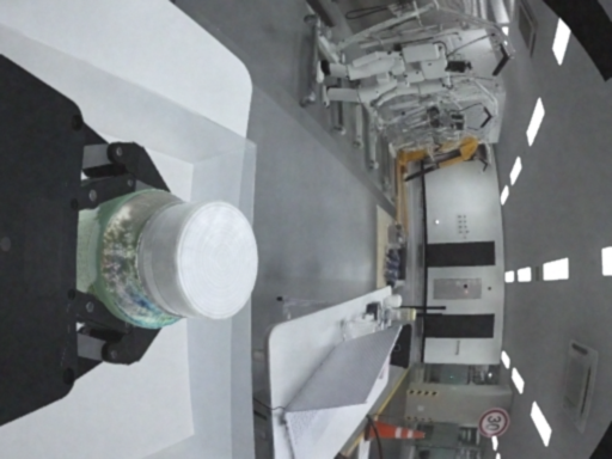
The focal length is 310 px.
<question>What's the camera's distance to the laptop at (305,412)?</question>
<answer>73.3 centimeters.</answer>
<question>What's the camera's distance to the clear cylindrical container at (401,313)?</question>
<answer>153.5 centimeters.</answer>
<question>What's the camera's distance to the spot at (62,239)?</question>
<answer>6.2 centimeters.</answer>
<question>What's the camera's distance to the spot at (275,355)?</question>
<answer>65.5 centimeters.</answer>
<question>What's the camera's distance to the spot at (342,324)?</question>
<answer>102.0 centimeters.</answer>
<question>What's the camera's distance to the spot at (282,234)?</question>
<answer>198.1 centimeters.</answer>
